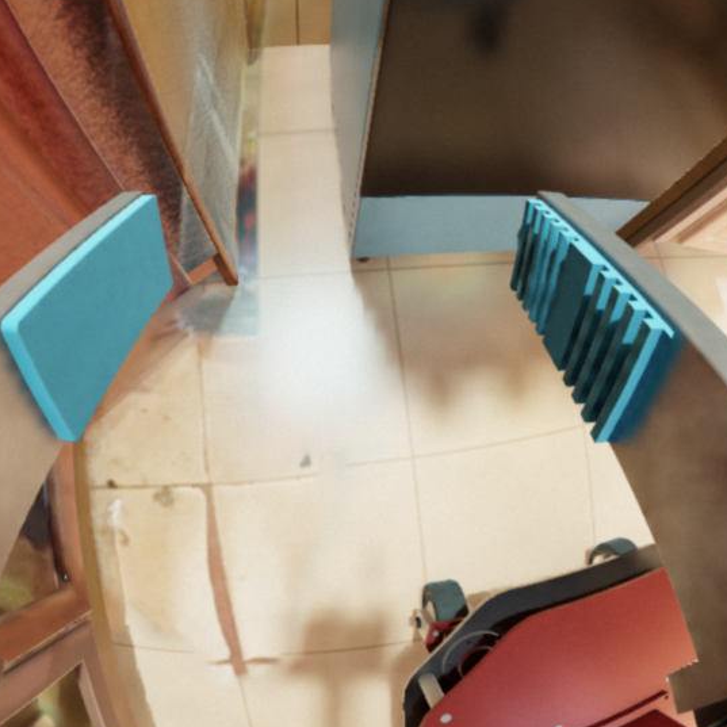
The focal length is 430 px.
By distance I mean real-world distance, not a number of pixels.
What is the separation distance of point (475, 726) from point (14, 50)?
705 mm

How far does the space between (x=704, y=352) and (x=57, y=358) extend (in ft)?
0.259

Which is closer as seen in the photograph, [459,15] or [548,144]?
[459,15]

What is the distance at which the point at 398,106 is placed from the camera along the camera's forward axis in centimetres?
36.4

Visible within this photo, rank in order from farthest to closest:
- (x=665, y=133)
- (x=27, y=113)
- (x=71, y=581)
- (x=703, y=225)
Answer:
(x=703, y=225), (x=71, y=581), (x=665, y=133), (x=27, y=113)

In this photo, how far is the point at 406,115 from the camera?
379 mm

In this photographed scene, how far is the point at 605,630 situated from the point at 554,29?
2.039 ft

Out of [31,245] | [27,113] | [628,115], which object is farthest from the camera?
[628,115]

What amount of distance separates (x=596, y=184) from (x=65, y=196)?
2.193ft

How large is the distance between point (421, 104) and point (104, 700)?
88.3 cm

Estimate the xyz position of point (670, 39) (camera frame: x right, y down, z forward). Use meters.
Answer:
(0.307, -0.300, 0.250)

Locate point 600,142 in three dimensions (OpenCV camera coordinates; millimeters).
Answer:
(304, -268, 429)

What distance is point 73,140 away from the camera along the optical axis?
0.775 feet

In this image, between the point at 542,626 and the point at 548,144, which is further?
the point at 548,144

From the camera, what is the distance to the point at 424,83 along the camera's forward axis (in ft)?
1.093

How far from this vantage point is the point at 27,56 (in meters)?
0.153

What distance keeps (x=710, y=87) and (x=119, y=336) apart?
0.593m

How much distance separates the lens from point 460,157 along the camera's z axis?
18.05 inches

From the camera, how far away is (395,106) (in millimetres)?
363

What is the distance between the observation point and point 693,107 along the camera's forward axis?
0.343 metres

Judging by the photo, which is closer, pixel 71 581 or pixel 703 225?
pixel 71 581

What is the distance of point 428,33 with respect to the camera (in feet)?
0.894

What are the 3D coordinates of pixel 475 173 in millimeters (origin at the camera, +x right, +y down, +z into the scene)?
(146, -240, 495)
